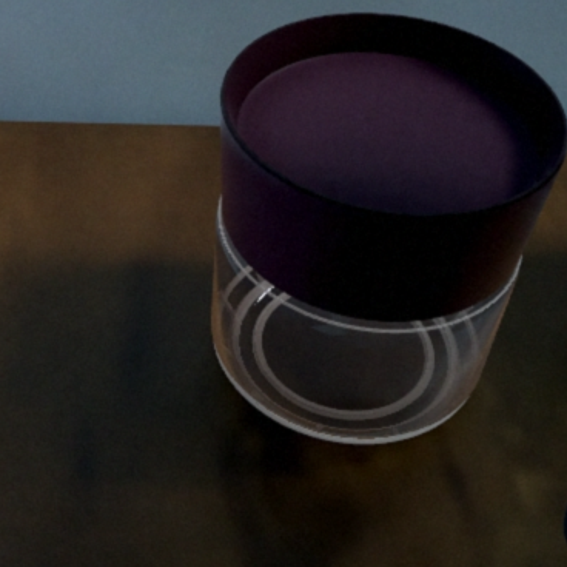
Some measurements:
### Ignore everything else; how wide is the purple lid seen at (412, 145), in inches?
3.4 in.

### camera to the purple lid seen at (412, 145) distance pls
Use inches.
11.2 in.

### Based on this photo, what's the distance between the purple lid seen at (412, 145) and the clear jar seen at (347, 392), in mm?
72 mm.

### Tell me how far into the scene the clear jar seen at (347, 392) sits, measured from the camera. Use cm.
29.3 cm.

